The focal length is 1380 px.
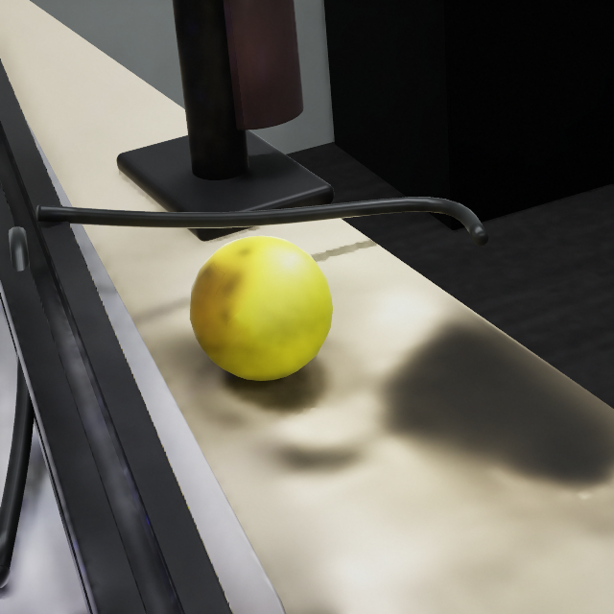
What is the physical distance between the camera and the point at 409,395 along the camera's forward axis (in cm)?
39.6

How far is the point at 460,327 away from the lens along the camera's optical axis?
16.80 inches

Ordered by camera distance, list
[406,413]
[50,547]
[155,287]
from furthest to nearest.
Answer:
1. [155,287]
2. [406,413]
3. [50,547]

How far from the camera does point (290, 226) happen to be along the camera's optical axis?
1.623 ft

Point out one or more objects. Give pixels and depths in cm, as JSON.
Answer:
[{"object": "yellow ball", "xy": [271, 332], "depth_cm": 38.3}]

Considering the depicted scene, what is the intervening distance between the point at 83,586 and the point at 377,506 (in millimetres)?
85

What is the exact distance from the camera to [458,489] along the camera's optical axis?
1.170 feet

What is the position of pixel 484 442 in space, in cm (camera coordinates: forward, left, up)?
(37.4, -4.8, -3.7)

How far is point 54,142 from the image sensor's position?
57.8 centimetres

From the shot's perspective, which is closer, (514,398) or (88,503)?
(88,503)

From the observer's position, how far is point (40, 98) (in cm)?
62.4

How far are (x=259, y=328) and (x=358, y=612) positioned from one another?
0.094m

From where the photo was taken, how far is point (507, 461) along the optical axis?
0.366m

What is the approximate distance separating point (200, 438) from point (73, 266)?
63 mm

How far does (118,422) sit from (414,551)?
79 millimetres

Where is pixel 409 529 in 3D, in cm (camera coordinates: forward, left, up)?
(34.4, -2.6, -5.6)

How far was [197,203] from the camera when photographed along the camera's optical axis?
500 mm

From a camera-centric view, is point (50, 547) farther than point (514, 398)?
No
